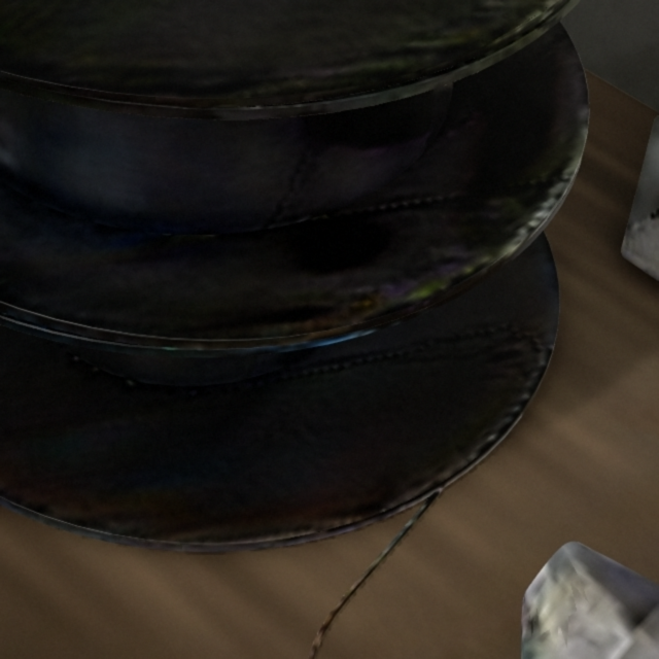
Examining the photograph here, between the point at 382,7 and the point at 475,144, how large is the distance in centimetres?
8.0

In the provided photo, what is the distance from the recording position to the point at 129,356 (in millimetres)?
481

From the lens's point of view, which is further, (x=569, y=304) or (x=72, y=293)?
(x=569, y=304)

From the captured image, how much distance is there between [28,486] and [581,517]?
13.9cm

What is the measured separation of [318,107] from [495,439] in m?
0.146

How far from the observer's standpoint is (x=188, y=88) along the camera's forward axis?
357 millimetres

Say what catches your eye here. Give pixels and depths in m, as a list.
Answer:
- filament spool (89, 181): 0.416 m

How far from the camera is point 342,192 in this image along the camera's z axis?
43.0cm

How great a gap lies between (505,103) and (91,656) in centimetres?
17.2

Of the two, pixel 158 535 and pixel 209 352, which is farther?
pixel 158 535

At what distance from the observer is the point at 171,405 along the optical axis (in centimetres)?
48.1

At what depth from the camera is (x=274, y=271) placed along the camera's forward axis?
415mm

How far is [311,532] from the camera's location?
0.452m

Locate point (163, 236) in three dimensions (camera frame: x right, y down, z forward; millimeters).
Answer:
(-38, -21, 422)

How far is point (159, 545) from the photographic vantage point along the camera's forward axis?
1.469ft

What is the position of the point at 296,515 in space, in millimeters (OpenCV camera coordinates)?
(-8, 46, 456)

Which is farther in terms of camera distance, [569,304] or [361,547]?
[569,304]

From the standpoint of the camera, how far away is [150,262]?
1.361 feet
